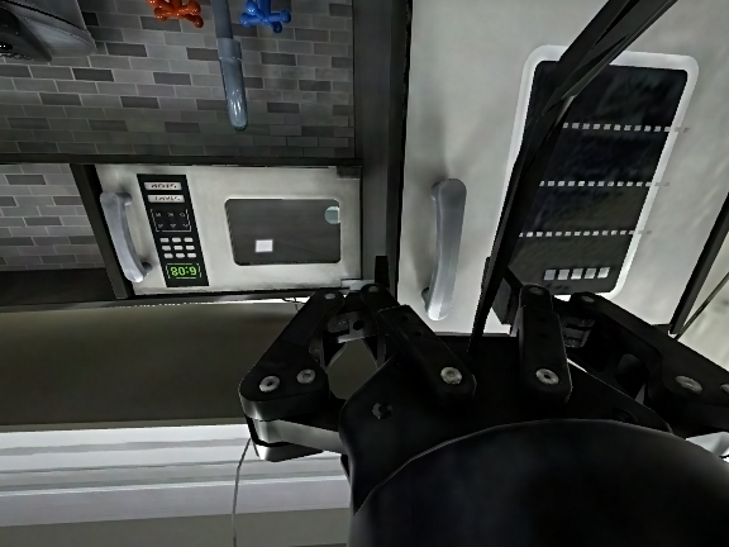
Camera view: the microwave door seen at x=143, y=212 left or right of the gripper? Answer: left
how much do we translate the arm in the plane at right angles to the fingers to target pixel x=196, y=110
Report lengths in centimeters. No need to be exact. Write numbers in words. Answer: left twenty-nine centimetres, then up ten centimetres
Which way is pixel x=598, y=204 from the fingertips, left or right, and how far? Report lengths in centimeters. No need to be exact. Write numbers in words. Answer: right thirteen centimetres
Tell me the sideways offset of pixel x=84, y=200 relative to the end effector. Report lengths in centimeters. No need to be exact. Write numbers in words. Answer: left thirty-four centimetres
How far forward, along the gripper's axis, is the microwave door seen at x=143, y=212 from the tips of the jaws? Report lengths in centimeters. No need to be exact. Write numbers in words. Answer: fifteen centimetres
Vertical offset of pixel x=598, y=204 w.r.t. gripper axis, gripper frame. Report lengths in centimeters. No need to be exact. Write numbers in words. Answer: up two centimetres
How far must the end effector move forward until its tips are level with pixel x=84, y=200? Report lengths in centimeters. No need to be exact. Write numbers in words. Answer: fourteen centimetres
